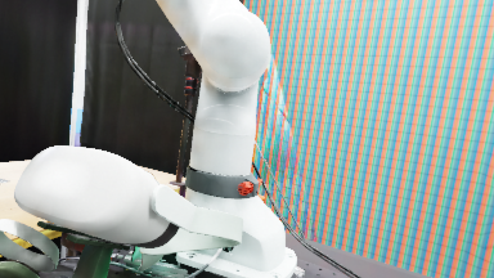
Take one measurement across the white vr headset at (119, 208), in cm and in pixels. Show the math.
Real size: about 23.4 cm
Opposite edges: (29, 163), (201, 249)
Apparent size = sqrt((201 - 29)^2 + (249 - 163)^2) = 192 px
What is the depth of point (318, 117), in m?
1.201
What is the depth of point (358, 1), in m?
1.124
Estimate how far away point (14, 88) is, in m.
1.242
